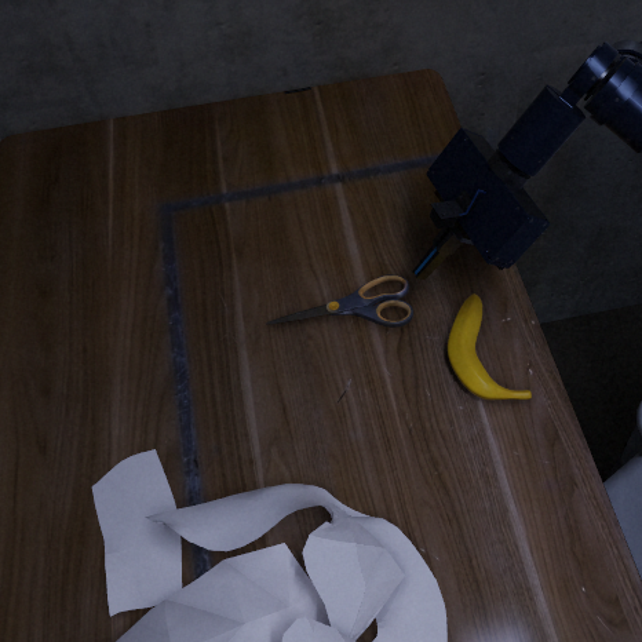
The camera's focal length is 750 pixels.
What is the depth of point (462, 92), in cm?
137.5
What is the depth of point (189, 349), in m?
1.00
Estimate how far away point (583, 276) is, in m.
1.92
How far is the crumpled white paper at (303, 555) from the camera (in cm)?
83.8
